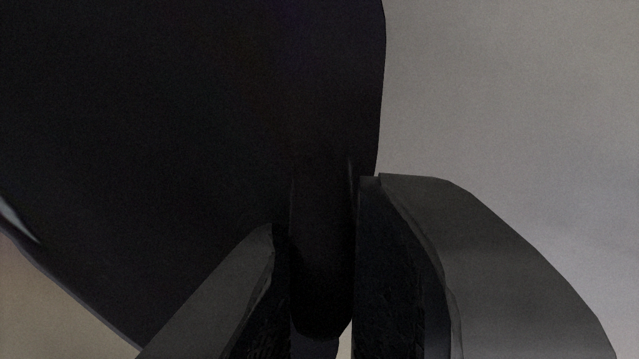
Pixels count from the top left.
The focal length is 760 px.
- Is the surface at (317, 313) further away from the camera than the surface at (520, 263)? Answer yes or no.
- Yes.
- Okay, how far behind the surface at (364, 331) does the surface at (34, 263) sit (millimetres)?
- Approximately 129 millimeters.
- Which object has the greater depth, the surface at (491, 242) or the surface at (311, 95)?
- The surface at (311, 95).
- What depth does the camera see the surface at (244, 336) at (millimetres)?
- Approximately 94 millimeters.
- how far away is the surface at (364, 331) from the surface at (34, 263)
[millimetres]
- Approximately 159 millimeters.
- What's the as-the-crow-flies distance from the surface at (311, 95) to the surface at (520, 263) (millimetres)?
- Approximately 43 millimeters.
